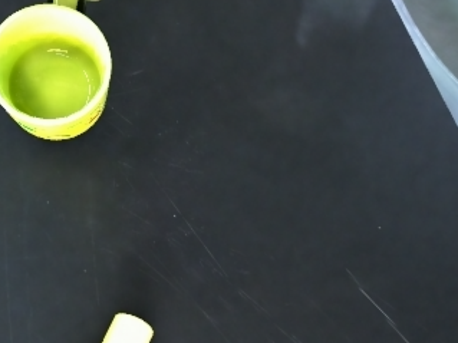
Verify: width of the mug at (x=32, y=69) > 2 in? -> yes
